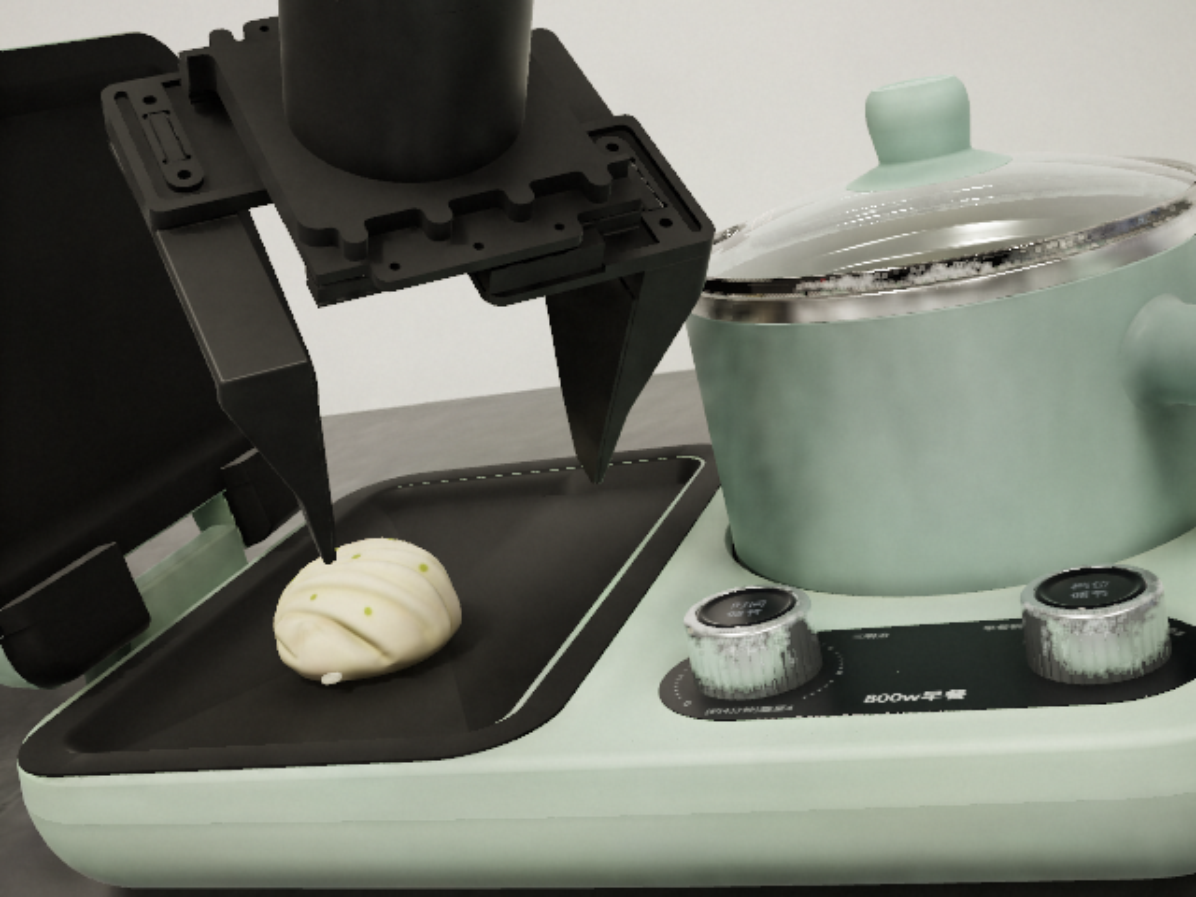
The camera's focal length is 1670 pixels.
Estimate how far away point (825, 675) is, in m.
0.421
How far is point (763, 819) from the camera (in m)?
0.392
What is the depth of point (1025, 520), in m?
0.449
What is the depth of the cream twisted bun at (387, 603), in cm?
49.6
